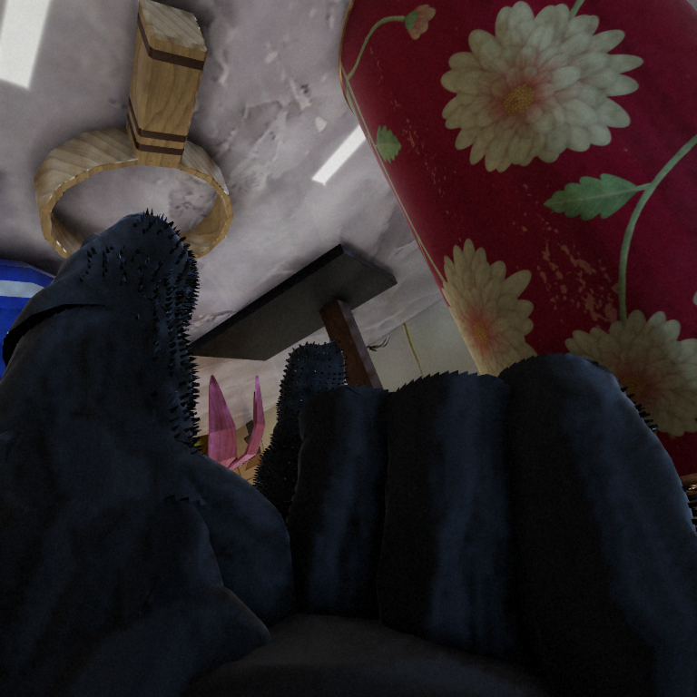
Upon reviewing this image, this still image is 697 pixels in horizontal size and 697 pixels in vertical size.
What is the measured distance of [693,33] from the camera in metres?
0.102

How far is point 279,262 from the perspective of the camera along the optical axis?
0.286m

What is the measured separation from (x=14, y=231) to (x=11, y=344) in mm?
153

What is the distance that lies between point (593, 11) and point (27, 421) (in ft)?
0.466

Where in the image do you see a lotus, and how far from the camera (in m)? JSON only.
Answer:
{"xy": [223, 435], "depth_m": 0.328}

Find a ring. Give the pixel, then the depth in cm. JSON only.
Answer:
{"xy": [174, 34], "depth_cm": 12.1}

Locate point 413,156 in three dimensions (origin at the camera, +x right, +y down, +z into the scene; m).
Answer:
(0.020, -0.060, 0.134)

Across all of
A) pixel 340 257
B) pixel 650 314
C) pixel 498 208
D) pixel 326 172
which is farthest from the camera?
pixel 340 257

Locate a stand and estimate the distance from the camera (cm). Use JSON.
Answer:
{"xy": [346, 270], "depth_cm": 31.5}

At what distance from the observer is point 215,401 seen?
1.075 ft

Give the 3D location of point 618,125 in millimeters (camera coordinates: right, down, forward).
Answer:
(61, -50, 97)

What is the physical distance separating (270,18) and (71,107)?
0.240ft

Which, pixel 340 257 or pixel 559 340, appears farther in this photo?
pixel 340 257

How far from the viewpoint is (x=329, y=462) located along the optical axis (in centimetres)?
6.1

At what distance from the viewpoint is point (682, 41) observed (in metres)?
0.100

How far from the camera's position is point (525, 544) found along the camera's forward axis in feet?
0.146

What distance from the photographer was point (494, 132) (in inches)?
4.35

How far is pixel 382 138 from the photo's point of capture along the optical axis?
0.486 feet

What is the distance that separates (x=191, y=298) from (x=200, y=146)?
0.120 metres

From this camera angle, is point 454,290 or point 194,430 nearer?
point 194,430
